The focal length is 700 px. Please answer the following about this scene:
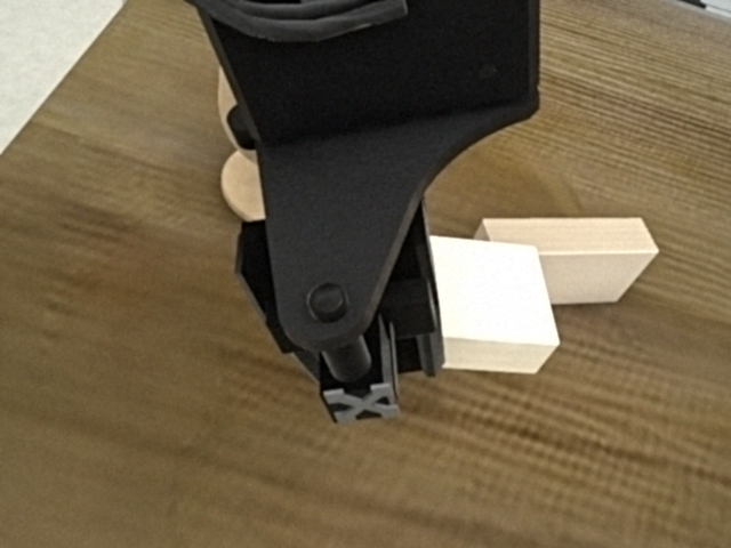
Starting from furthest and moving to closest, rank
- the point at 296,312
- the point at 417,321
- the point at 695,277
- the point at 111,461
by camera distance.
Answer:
the point at 695,277
the point at 111,461
the point at 417,321
the point at 296,312

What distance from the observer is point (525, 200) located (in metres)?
0.282

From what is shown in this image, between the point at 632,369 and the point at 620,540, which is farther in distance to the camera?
the point at 632,369

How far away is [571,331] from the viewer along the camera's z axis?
24.5cm

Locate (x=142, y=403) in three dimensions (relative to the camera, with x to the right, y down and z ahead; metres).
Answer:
(-0.062, 0.036, 0.197)

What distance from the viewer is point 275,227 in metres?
0.104

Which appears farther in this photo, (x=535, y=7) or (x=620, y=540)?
(x=620, y=540)

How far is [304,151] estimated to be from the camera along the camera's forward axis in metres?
0.113

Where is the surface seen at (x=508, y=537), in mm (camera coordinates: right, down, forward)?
(40, 73, 196)

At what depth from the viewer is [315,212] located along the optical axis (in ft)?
0.343

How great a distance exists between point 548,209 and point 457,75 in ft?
0.612

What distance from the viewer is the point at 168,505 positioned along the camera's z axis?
182mm

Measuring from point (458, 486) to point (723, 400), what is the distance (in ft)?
0.346

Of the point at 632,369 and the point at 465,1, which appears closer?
the point at 465,1

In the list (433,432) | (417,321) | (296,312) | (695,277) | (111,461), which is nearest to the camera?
(296,312)

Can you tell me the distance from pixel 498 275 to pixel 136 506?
109 millimetres

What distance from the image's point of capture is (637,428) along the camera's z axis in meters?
0.227

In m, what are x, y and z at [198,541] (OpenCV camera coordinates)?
(-0.042, 0.068, 0.178)

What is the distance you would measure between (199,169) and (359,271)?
0.568ft

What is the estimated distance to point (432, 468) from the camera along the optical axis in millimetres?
203

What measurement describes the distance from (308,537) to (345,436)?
0.031m

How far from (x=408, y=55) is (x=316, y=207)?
0.026m

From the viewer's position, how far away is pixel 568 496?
8.16 inches
